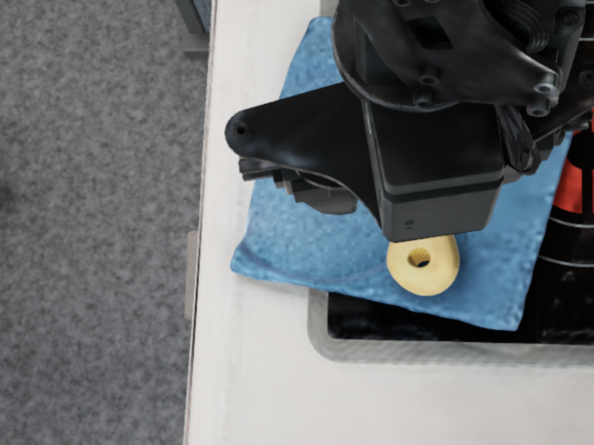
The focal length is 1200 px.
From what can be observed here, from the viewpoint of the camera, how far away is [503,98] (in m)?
0.26

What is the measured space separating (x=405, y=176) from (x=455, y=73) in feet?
0.10

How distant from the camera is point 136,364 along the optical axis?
111.0 centimetres

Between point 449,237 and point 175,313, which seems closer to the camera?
point 449,237

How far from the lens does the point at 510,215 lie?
0.45 meters

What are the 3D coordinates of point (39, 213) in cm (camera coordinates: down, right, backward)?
(-0.9, -24.8, -115.8)

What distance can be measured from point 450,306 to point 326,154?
140 millimetres

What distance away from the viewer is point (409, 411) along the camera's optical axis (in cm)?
44.2

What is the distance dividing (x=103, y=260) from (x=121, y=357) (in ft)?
0.31

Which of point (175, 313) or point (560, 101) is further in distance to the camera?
point (175, 313)

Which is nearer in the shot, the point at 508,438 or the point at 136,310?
the point at 508,438

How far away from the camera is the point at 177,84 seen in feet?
3.87

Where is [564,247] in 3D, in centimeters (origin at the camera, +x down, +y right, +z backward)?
(1.0, 10.0, -44.8)

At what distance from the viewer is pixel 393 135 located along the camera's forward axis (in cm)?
27.3

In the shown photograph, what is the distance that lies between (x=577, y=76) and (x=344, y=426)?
17.8 centimetres

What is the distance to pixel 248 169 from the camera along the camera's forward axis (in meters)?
0.34

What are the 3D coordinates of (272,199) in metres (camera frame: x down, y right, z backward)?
(-0.009, -0.010, -0.465)

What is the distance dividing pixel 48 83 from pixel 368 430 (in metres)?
0.83

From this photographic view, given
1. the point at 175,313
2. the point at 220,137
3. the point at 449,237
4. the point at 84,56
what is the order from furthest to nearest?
1. the point at 84,56
2. the point at 175,313
3. the point at 220,137
4. the point at 449,237

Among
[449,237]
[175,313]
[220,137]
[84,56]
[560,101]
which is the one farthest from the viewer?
[84,56]

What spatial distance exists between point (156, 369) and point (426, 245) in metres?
0.71

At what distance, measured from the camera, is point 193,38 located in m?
1.17

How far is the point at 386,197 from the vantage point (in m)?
0.28
